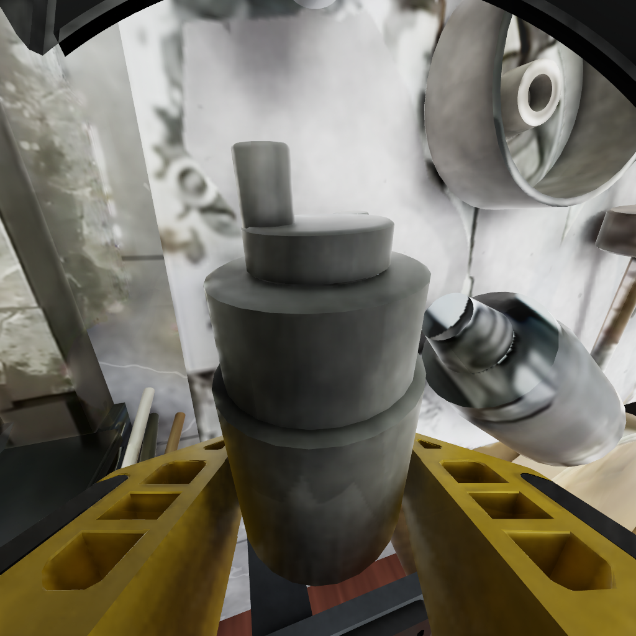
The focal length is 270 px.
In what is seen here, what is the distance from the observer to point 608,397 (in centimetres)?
9.5

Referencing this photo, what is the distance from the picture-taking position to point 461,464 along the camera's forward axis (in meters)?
0.07

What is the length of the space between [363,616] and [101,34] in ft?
2.35

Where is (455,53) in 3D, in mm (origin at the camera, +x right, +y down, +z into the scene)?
(38, -73, 73)

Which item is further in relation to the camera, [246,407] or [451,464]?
[451,464]

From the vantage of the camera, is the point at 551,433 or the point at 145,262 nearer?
the point at 551,433

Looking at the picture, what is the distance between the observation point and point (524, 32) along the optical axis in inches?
3.40

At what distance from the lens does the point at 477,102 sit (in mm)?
70

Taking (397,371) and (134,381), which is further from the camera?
(134,381)

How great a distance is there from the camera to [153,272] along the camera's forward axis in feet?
1.63

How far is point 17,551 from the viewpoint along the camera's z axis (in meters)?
0.04

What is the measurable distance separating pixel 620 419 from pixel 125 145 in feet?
2.03

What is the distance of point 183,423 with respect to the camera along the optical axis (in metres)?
0.60

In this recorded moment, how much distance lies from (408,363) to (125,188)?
1.856 ft

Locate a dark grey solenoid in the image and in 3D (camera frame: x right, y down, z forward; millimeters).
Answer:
(318,455), at (0, 23, 44)

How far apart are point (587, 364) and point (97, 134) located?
0.61m

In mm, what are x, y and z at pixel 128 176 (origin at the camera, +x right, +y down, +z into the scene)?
(-312, -233, 440)

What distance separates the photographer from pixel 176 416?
596 millimetres
